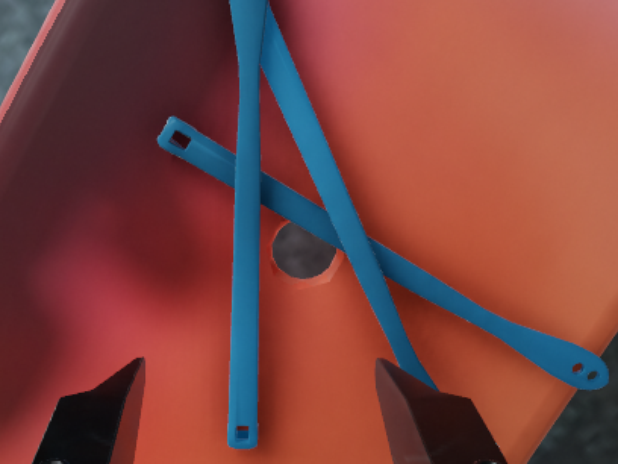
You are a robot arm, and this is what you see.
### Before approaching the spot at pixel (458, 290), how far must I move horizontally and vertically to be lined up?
right 0.055 m, then up 0.005 m

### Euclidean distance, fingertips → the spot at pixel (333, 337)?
0.044 m

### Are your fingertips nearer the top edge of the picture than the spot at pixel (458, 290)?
no

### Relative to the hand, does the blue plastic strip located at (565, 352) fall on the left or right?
right

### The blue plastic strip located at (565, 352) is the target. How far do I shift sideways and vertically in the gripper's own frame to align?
right 0.085 m, then down 0.012 m

